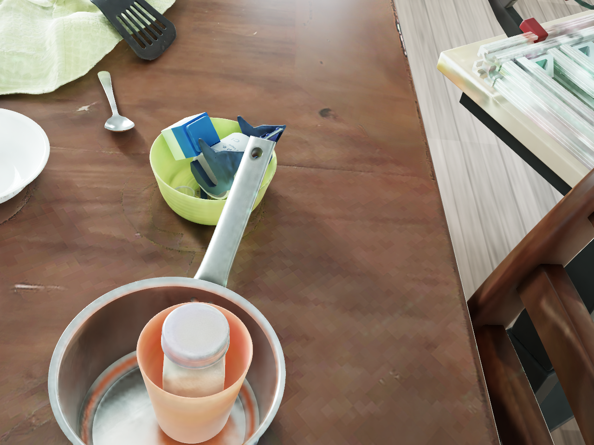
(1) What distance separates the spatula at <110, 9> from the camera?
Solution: 831 mm
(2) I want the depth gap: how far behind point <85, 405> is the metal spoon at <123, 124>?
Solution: 235 mm
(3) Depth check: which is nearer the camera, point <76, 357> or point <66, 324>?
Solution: point <76, 357>
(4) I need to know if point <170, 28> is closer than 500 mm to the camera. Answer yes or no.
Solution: no
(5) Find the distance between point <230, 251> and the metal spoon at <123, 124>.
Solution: 281 mm
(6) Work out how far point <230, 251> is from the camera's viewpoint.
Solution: 546 mm
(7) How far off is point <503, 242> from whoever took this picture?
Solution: 1786 mm
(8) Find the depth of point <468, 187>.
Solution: 1915 mm
